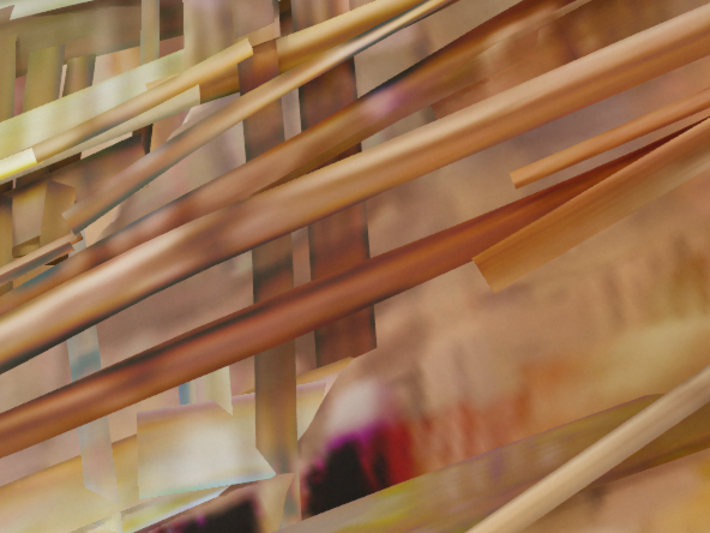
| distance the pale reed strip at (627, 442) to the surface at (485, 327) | 4.9cm |
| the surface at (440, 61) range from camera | 89.7cm |
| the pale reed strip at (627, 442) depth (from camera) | 81.8cm |
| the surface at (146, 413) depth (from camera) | 86.8cm |
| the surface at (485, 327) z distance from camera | 85.5cm |
